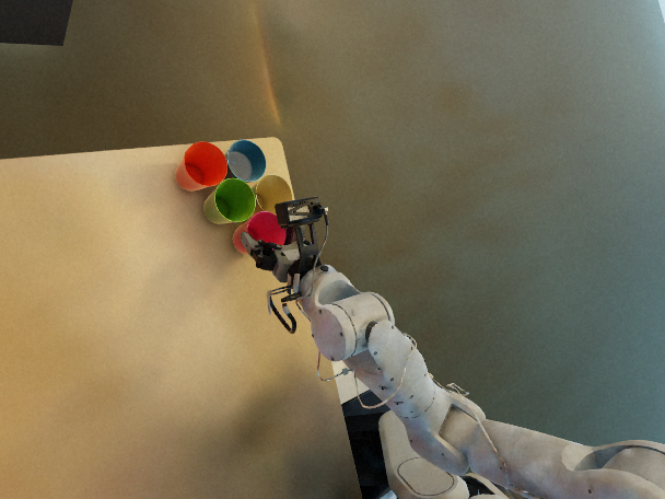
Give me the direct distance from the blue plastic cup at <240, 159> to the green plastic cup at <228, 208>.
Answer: 3.8 inches
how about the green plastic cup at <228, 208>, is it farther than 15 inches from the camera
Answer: Yes
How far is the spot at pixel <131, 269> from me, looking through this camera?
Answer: 28.7 inches
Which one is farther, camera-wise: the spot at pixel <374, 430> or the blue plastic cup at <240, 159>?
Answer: The spot at pixel <374, 430>
